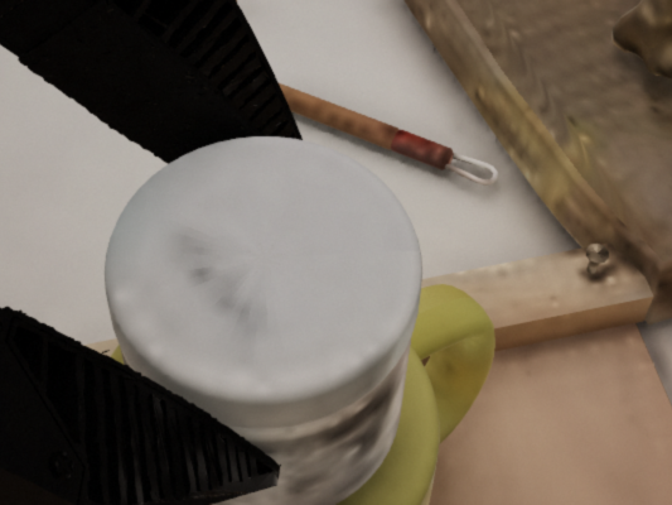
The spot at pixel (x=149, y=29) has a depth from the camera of 264 mm.
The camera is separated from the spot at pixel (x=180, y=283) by 252 mm.
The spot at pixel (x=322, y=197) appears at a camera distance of 263 mm.
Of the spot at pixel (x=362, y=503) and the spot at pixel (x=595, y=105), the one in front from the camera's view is the spot at pixel (x=362, y=503).
